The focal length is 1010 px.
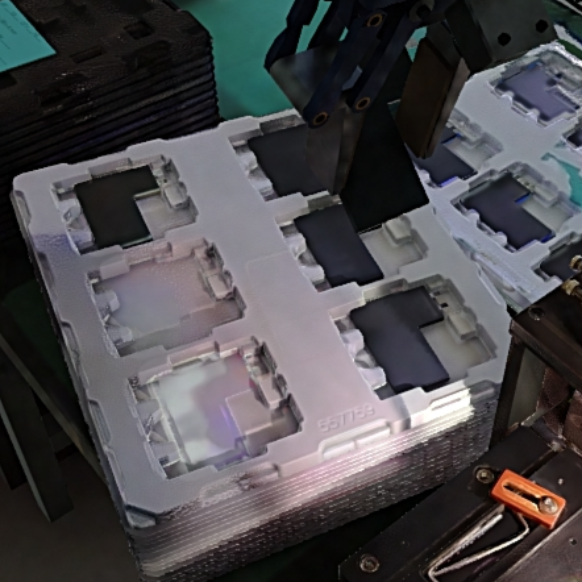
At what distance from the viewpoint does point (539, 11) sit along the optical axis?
0.319 meters

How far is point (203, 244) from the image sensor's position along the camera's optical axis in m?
0.736

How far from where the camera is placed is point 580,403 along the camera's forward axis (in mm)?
569

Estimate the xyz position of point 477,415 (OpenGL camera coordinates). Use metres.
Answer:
(0.122, -0.081, -0.651)

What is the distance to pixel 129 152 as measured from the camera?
799 mm

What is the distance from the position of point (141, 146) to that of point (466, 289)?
0.933 ft

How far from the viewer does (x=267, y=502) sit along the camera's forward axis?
0.622 meters

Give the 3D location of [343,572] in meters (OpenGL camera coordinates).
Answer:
(0.029, -0.154, -0.555)

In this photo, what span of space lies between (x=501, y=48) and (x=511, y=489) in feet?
1.118

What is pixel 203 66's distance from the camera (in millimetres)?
873

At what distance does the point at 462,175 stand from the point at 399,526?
1.354ft

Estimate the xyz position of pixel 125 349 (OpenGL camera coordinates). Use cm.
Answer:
(-10.7, -3.9, -68.1)

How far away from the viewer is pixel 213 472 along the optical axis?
603mm

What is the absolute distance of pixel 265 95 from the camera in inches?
38.56

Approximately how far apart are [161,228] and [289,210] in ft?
0.311

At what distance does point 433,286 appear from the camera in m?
0.702
